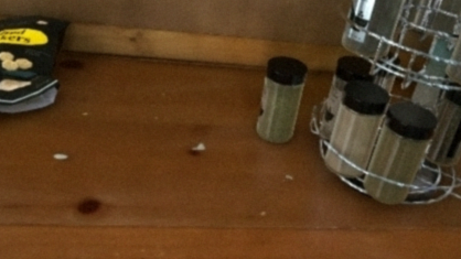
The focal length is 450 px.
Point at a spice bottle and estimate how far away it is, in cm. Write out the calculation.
Position in the image: (277, 106)
Endpoints: (260, 106), (297, 114)
Apparent span = √((297 − 260)² + (114 − 106)²) = 38 px
Actual span ≈ 4.3 cm
Depth = focal length × actual span ÷ apparent span = 450 × 4.3 ÷ 38 = 50.9 cm
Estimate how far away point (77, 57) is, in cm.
61.0
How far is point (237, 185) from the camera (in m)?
0.444
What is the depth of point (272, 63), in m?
0.481
